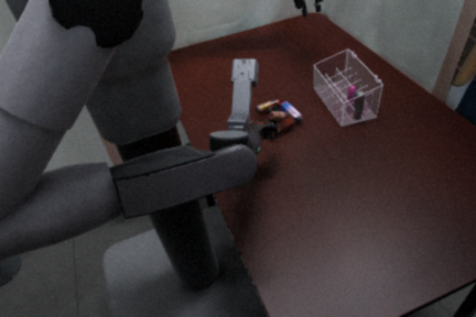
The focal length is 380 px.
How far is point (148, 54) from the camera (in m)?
0.548
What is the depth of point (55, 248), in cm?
161.6
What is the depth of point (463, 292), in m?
1.327
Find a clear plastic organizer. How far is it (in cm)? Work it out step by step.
Location: (355, 73)
Edges: (326, 104), (371, 72)
Size in the image = √((371 - 326)² + (104 - 72)²) = 55 px
Physical size ≈ 12.8 cm
Distance from the camera = focal length × physical size / size in the image = 380 × 12.8 / 55 = 88.4 cm
